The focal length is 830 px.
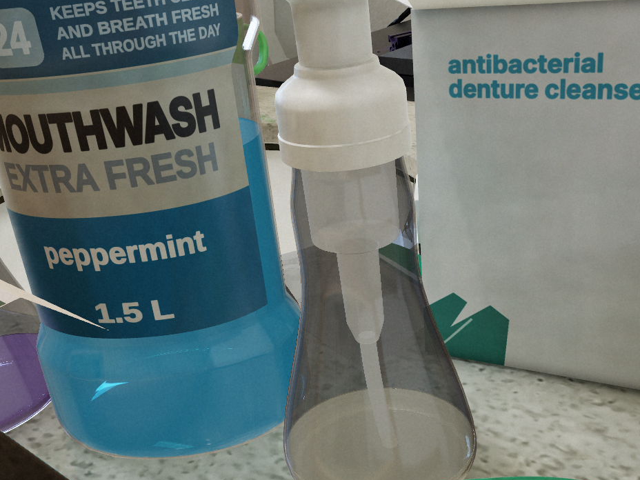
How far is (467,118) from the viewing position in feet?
1.11

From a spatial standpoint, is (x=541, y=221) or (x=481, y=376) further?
(x=481, y=376)

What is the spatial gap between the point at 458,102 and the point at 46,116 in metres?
0.16

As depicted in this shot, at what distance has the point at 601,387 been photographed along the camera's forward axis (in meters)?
0.35

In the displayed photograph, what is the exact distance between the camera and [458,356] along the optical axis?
1.261 feet

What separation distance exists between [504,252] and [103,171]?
0.556 feet

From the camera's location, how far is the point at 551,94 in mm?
319

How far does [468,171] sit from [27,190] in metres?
0.17

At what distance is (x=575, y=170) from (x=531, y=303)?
62 millimetres

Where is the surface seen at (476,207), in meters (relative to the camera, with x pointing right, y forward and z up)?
(0.065, 0.351, 0.013)

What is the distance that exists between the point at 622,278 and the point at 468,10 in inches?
4.78

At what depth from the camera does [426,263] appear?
373 mm

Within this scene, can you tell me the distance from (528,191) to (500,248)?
0.095ft

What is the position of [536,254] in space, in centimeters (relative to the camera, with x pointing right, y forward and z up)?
(8.9, 34.7, -0.6)

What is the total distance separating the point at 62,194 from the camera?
0.966ft

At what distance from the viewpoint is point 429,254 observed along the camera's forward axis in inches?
14.58

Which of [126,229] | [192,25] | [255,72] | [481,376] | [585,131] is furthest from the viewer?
[255,72]

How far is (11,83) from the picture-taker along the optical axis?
0.28 m

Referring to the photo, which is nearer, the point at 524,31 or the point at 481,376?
the point at 524,31

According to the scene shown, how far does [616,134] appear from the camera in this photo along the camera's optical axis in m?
0.31

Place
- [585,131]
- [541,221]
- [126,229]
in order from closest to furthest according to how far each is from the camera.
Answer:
1. [126,229]
2. [585,131]
3. [541,221]

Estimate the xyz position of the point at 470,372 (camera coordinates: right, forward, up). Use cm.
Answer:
(6.8, 37.5, -6.0)

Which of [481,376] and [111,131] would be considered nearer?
[111,131]
